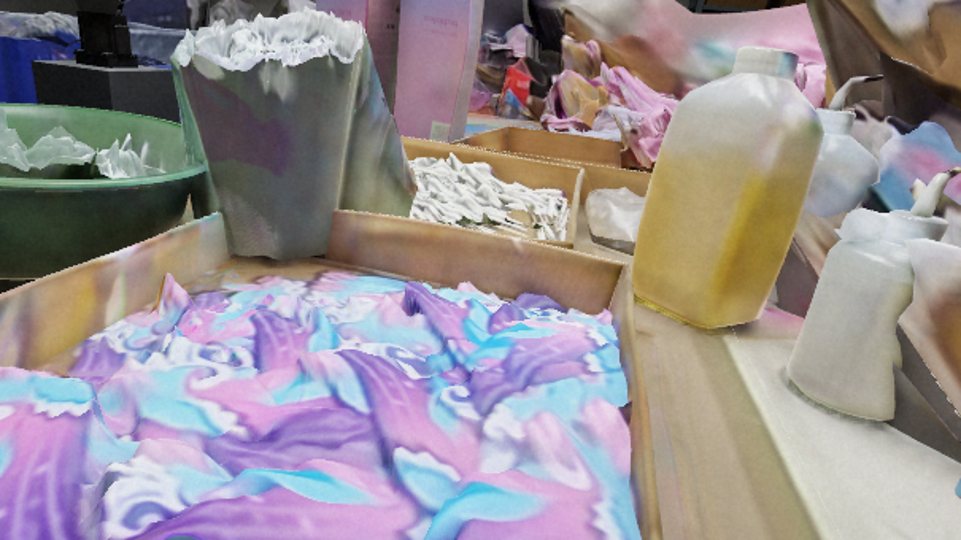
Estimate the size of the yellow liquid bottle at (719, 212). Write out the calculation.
Actual span ≈ 19.3 cm
Opposite edges: (684, 320), (766, 74)
Apparent span = √((766 - 684)² + (320 - 74)²) = 259 px
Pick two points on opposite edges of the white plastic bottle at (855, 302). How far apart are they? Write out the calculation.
Actual span ≈ 11.2 cm
Opposite edges: (837, 409), (866, 238)
Apparent span = √((866 - 837)² + (409 - 238)²) = 173 px
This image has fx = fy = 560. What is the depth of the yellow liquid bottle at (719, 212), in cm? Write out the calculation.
Depth = focal length × actual span / apparent span = 560 × 19.3 / 259 = 41.7 cm
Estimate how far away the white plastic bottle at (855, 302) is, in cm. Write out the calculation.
Depth = focal length × actual span / apparent span = 560 × 11.2 / 173 = 36.3 cm
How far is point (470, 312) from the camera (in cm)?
38.7
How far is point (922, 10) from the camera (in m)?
0.464
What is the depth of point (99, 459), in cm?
21.9
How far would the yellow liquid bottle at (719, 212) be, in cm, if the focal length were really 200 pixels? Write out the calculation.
Depth = focal length × actual span / apparent span = 200 × 19.3 / 259 = 14.9 cm
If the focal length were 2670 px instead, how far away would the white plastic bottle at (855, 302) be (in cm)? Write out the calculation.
Depth = focal length × actual span / apparent span = 2670 × 11.2 / 173 = 172.9 cm
